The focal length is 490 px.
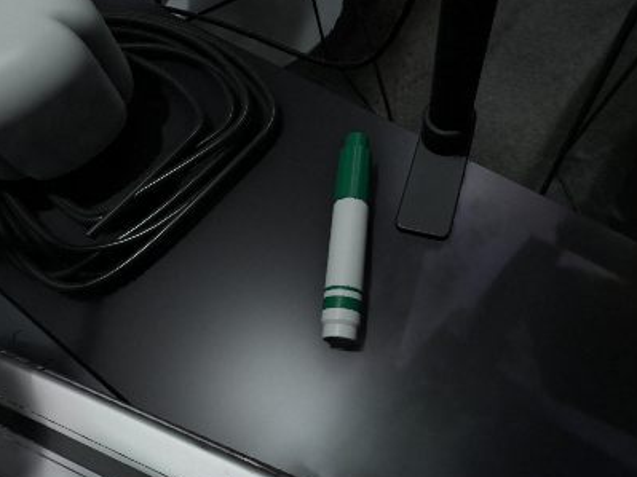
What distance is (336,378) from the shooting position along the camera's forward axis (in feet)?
0.742

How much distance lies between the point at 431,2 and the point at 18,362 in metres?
1.594

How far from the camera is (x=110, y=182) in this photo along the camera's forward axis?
0.294 meters

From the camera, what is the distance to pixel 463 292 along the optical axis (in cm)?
23.6

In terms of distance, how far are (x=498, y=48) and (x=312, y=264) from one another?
4.473 ft

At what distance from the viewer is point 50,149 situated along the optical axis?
254 mm

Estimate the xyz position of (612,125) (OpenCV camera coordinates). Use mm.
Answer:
(744, -286, 1223)

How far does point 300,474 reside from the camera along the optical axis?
211 millimetres

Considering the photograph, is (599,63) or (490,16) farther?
(599,63)

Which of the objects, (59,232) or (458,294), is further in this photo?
(59,232)

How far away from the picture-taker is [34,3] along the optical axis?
23.6cm

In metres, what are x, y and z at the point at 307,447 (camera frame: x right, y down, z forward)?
(-0.005, 0.093, 0.215)

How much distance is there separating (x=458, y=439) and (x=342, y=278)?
0.283 feet

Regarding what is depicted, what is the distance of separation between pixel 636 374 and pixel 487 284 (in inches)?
2.84

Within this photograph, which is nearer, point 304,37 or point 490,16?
point 490,16

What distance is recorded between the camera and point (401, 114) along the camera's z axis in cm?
133.5

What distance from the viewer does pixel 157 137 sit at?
304 mm
